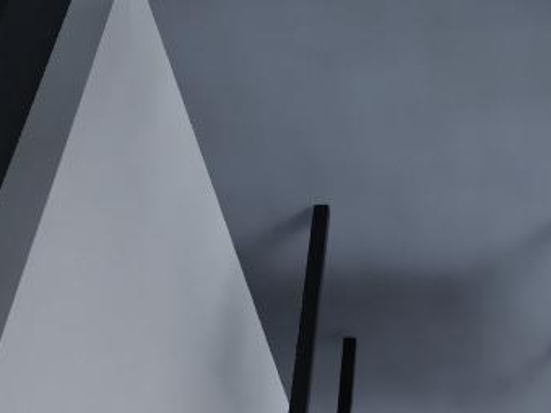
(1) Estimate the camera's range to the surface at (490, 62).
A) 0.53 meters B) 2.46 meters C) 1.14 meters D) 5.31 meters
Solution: C
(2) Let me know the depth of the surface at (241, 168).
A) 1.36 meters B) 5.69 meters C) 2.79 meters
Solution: A
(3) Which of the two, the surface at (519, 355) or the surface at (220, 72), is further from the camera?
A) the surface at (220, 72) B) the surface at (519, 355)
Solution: B
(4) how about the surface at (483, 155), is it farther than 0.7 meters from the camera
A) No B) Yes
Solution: B
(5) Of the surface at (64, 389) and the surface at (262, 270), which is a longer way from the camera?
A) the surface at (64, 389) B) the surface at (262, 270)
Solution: B
